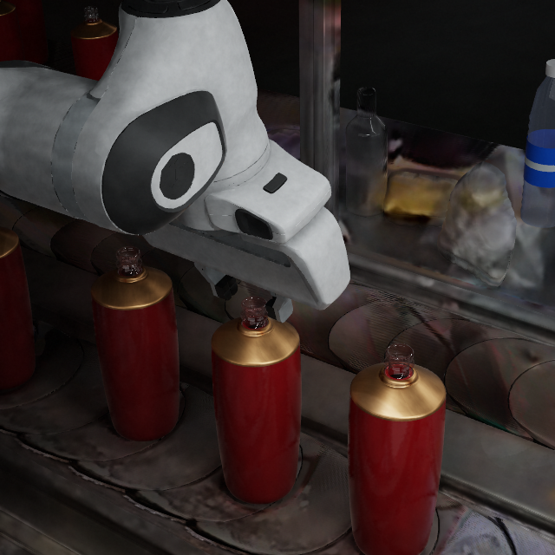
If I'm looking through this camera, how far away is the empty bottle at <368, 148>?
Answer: 1.47 m.
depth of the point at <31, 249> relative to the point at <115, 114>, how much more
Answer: 0.77 m.
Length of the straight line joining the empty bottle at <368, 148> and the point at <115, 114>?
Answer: 0.84 m.
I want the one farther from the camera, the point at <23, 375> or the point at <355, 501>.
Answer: The point at <23, 375>.
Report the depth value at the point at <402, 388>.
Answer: 0.84 m.
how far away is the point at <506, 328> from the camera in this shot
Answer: 1.25 m.
